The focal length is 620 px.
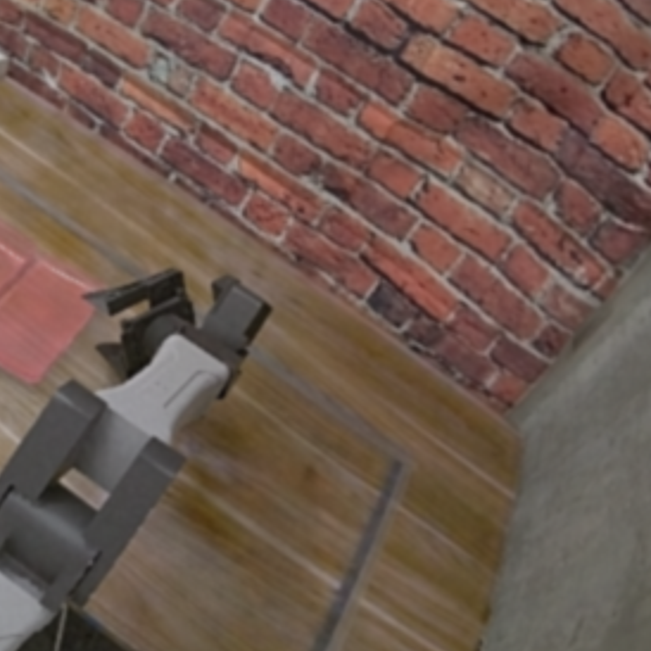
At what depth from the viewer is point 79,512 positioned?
351 mm

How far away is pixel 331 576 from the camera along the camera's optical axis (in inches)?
29.51

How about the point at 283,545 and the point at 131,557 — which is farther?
the point at 283,545

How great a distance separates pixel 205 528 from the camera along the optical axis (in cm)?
70.9

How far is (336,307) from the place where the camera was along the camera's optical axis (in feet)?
3.71

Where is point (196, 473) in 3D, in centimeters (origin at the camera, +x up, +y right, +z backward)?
(-18.9, -16.0, -75.4)

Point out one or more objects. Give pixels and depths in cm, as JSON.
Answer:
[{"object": "pink pencil case", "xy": [36, 324], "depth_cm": 75.8}]

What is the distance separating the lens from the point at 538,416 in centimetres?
116.2

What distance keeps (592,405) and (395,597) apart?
47.2 cm

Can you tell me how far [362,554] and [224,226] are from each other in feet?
2.11

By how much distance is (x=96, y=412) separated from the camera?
352 mm

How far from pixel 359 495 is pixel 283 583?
0.636ft

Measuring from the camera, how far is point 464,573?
85.6 centimetres

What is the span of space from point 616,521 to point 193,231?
829 millimetres

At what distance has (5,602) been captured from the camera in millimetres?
318

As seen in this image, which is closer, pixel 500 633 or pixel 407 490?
pixel 500 633

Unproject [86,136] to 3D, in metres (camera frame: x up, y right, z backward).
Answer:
(0.378, -0.468, -1.123)
